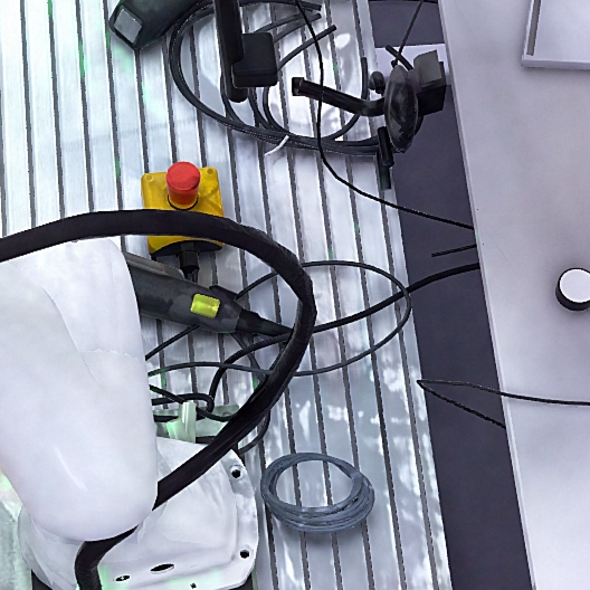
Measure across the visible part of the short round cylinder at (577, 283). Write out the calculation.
Physical span ~ 4.0 cm
Endpoints: (577, 268), (577, 310)
Span in pixels = 310 - 268 = 42 px
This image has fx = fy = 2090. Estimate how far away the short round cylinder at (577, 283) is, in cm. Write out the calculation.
Distance = focal length * physical span / span in pixels = 2090 * 4.0 / 42 = 199.0 cm
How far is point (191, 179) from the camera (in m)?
2.045
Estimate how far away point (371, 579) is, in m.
1.966
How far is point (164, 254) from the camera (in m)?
2.113
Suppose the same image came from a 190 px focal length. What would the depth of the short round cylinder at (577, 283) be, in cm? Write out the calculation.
Distance = focal length * physical span / span in pixels = 190 * 4.0 / 42 = 18.1 cm
